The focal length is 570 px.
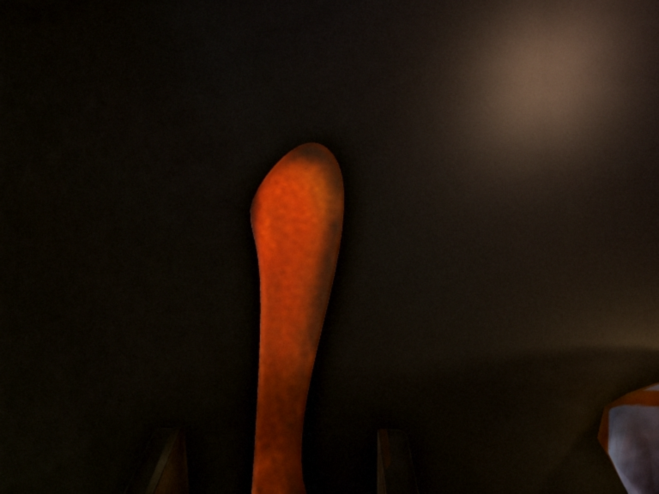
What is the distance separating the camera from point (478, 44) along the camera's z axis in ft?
0.599

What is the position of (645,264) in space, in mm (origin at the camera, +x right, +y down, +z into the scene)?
(91, 5, 163)

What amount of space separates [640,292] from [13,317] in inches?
6.92

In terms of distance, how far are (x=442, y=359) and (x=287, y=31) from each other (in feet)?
0.371

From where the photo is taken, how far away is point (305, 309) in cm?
15.4

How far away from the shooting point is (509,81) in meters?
0.179

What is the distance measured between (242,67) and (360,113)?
40 mm

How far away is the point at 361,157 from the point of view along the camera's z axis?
172mm

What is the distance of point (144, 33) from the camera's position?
183mm

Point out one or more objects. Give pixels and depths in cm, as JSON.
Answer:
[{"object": "orange knife", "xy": [304, 256], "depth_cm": 15.8}]

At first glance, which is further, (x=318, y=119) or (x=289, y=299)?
(x=318, y=119)

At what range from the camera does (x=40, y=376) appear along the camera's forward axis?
6.04 inches

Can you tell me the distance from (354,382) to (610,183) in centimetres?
9.6

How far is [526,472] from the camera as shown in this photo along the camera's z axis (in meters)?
0.148

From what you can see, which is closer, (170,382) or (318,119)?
(170,382)

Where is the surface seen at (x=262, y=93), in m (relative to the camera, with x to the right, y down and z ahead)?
(-0.021, -0.048, 0.177)

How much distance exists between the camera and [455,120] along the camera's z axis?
0.175 metres
